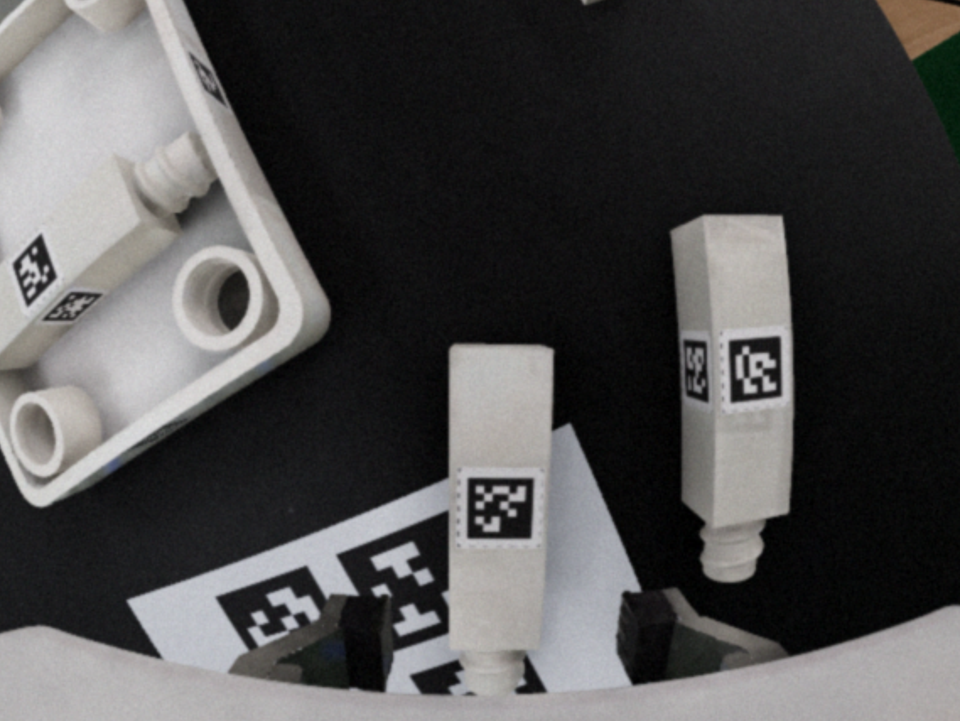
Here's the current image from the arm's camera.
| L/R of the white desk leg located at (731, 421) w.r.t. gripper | right |
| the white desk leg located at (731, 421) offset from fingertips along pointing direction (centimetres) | 4 |
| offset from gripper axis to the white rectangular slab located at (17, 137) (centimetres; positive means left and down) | (22, -16) |
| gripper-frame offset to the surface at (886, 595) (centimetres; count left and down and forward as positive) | (-19, 6, 6) |
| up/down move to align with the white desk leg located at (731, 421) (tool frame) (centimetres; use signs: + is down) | -4 |
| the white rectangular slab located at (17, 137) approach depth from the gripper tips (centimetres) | 7 |
